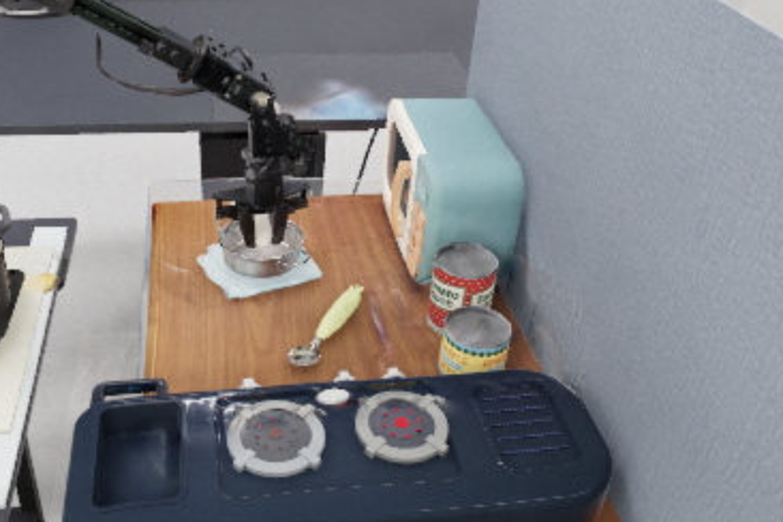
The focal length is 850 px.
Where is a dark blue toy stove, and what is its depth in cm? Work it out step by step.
Position in the image: (490, 456)
Edge pixels: (66, 488), (598, 431)
Apparent size = sqrt((598 - 66)^2 + (488 - 431)^2) = 535 px
Physical size ≈ 45.1 cm
Depth = focal length * physical size / apparent size = 850 * 45.1 / 535 = 71.7 cm
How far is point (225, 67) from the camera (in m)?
0.803
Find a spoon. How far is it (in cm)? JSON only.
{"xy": [311, 349], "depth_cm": 88.1}
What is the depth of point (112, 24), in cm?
76.5
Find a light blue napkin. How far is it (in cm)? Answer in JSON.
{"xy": [217, 268], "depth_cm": 99.9}
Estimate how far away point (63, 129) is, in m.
1.203
